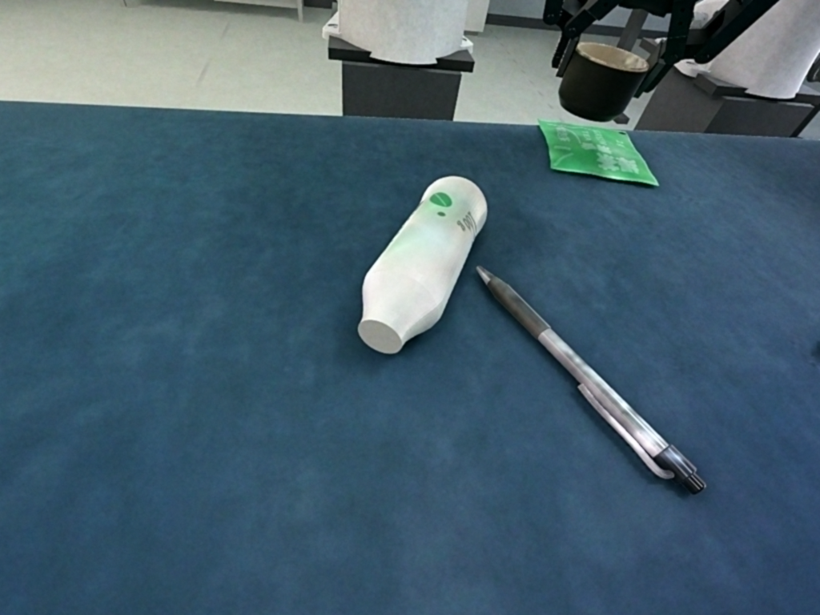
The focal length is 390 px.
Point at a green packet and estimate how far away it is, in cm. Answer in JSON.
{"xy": [620, 154], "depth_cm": 35.1}
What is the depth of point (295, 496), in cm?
14.3
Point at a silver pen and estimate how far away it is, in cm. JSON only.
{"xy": [665, 460], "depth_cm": 16.1}
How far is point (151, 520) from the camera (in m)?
0.13
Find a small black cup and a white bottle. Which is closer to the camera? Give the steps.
Small black cup: at (596, 66), depth ≈ 29.2 cm
White bottle: at (455, 222), depth ≈ 20.2 cm
Compare the depths: 20.2 < 29.2
Closer to the camera: white bottle
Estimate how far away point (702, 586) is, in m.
0.14
